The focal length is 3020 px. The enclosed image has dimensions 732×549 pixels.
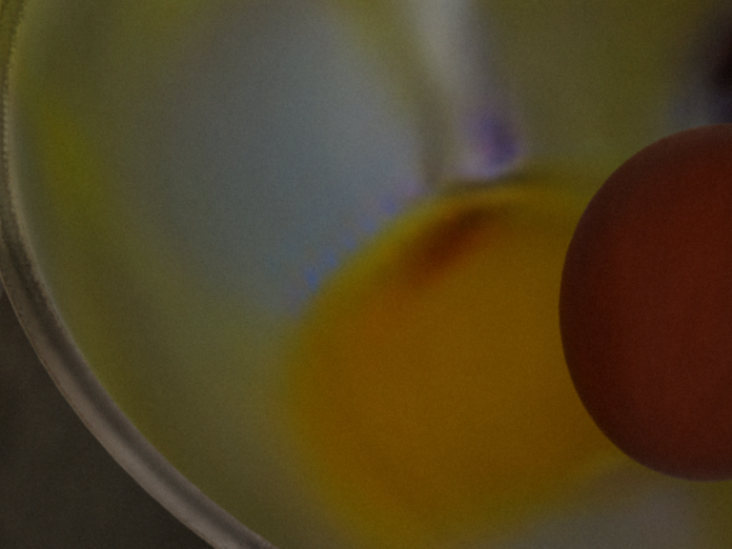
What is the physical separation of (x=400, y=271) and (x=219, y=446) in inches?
2.27

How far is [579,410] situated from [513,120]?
0.052 meters

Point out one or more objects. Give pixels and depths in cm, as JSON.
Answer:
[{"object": "dark brown egg", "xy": [680, 386], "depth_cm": 42.6}]

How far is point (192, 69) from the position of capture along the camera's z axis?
460 mm

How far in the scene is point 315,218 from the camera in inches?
18.63

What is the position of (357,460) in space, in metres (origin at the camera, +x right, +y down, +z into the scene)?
(-0.001, 0.028, 0.455)

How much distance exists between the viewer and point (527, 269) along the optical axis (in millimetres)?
484

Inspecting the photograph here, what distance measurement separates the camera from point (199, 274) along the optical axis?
45.3 cm

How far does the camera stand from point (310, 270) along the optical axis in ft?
1.541

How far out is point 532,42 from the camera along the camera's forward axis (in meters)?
0.490

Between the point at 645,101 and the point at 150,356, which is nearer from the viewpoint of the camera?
the point at 150,356

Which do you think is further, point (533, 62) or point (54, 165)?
point (533, 62)

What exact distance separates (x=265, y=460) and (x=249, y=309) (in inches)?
1.12

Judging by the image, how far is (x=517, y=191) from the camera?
488mm

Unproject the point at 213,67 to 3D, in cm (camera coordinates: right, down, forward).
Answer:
(-2.3, -3.2, 46.4)

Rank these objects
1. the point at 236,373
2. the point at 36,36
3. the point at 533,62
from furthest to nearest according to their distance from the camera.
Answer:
the point at 533,62
the point at 236,373
the point at 36,36

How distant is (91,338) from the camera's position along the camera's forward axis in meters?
0.414

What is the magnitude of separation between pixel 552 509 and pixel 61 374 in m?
0.105
